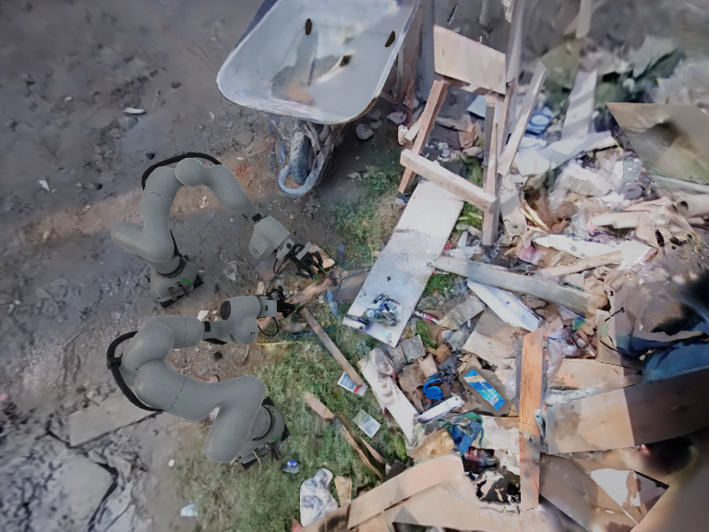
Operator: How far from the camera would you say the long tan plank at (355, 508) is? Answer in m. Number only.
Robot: 1.30
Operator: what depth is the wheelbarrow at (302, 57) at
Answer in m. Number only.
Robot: 1.88
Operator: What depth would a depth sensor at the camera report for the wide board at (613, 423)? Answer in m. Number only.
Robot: 1.09
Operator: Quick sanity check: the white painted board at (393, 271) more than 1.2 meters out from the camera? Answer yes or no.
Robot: yes
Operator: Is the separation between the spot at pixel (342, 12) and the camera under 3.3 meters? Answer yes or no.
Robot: yes
